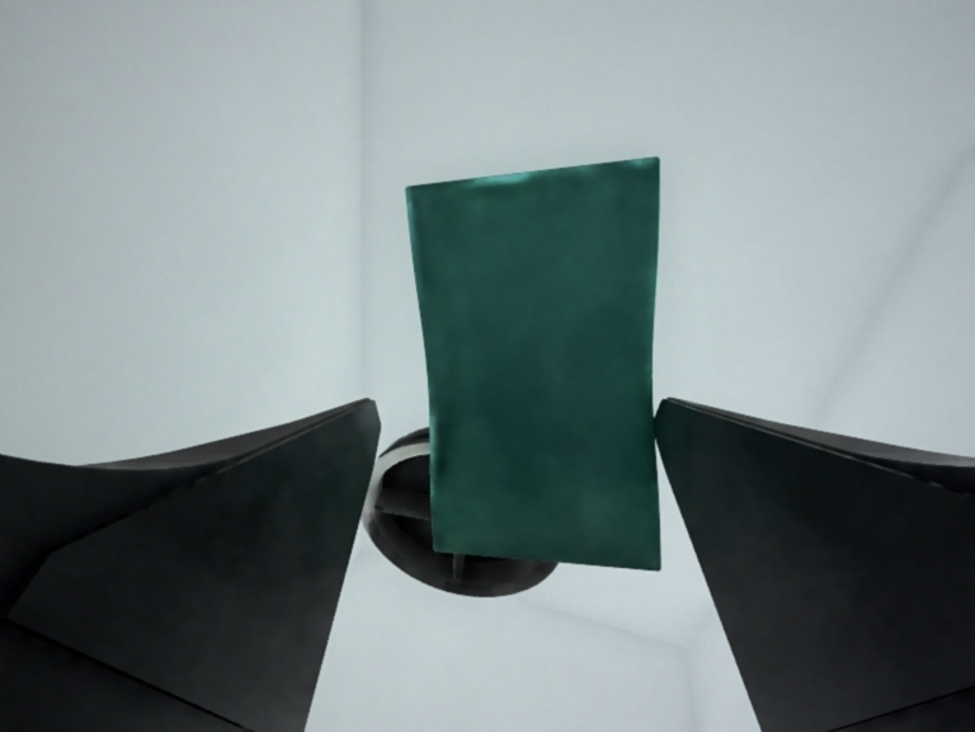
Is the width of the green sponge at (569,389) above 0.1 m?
No.
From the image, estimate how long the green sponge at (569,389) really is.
At full length, the green sponge at (569,389) measures close to 0.110 m.
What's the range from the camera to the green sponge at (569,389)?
The z-distance from the camera to the green sponge at (569,389) is 0.132 m.
